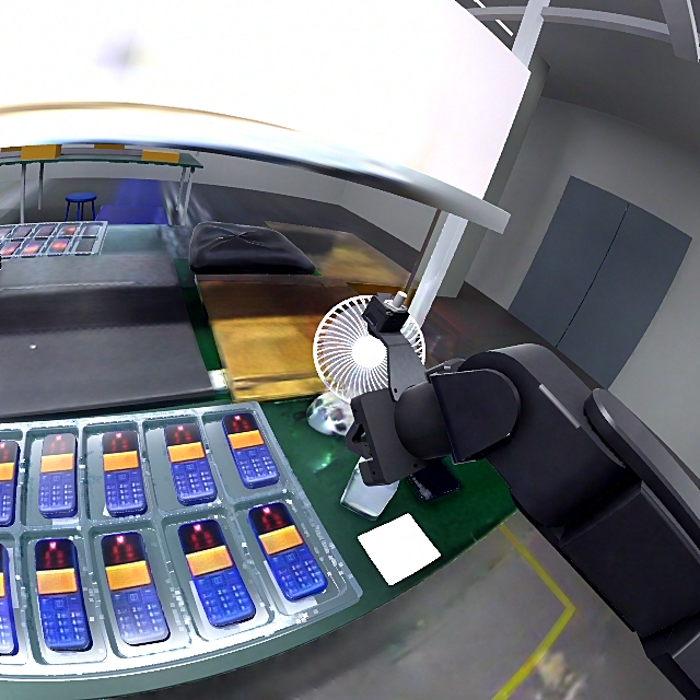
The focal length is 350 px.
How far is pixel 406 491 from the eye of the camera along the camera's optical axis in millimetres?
498

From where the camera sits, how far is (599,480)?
0.431ft

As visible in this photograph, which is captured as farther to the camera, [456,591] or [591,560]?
[456,591]

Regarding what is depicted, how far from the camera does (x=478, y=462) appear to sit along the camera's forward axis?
1.980 ft

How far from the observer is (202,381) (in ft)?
1.761

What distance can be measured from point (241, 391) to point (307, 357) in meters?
0.180

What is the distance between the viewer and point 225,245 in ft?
3.319

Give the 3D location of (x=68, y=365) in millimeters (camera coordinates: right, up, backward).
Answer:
(-467, -26, -441)

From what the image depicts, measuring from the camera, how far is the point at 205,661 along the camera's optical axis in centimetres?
21.9

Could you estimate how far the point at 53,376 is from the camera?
40.9cm

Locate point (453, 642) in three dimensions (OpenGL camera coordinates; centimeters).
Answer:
(35.7, -101.2, -85.8)

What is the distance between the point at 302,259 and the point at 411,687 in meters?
1.454

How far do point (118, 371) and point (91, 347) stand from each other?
9.1 cm

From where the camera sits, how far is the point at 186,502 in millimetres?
352

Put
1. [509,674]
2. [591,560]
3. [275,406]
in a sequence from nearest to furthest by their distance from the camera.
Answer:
[591,560], [275,406], [509,674]

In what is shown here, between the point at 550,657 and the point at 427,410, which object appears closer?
the point at 427,410

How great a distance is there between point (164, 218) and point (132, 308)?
95.7cm
